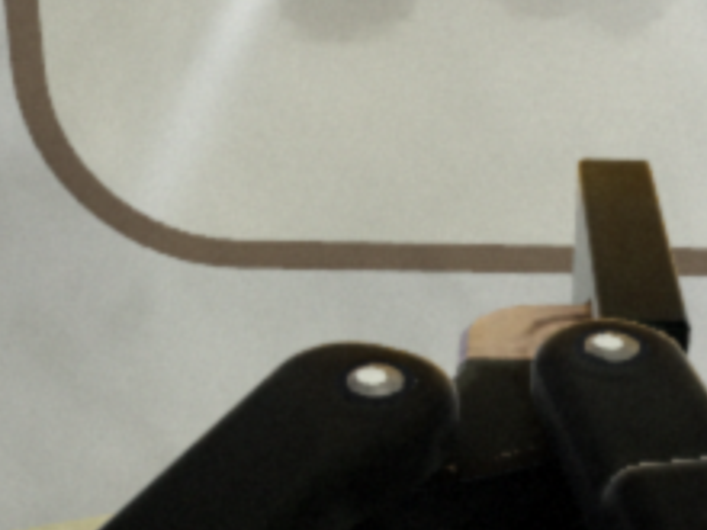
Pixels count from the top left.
- camera depth of the spot at 519,435: 123 millimeters
- further back: the spot at 11,94 or the spot at 480,493: The spot at 11,94
- the spot at 249,499 depth (from camera): 107 millimeters
- estimated 3D distance, the spot at 519,435 to the spot at 11,94: 259 millimeters
- depth at the spot at 303,274: 375 millimeters
- estimated depth of the spot at 698,493: 98 millimeters
- the spot at 480,493 distance from the spot at 249,499: 20 millimeters
